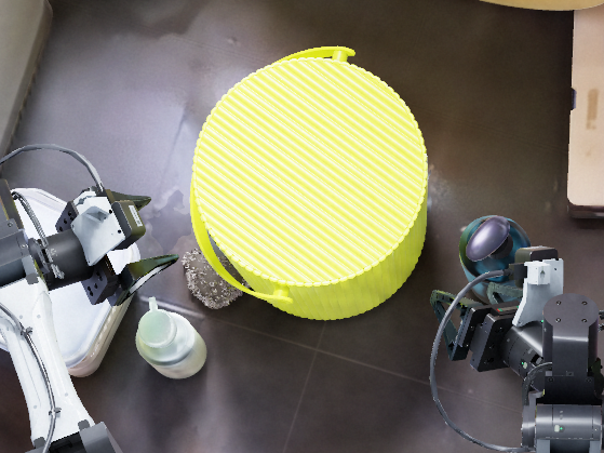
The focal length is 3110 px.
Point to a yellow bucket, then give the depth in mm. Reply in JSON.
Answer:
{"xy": [377, 285], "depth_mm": 3471}

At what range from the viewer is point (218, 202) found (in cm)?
336.9

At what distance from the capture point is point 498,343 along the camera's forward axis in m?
3.24

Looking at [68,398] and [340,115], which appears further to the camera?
[340,115]

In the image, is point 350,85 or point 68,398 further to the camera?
point 350,85

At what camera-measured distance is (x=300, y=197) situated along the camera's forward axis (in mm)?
3363

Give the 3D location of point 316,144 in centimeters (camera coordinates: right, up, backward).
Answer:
(1.5, 8.9, -337.4)

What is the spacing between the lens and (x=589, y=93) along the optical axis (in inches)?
141.34

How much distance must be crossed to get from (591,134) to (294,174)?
405mm

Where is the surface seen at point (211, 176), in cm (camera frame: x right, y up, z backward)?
(-9.8, 5.4, -337.7)

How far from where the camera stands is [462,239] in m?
3.45

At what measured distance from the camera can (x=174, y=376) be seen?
358.9 centimetres

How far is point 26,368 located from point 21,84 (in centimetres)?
56.4

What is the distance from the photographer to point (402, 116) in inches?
132.81

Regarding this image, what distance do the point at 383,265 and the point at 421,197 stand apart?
8.6 cm

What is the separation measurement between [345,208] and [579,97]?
0.38 m

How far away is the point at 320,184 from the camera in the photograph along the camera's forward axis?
336.4 cm
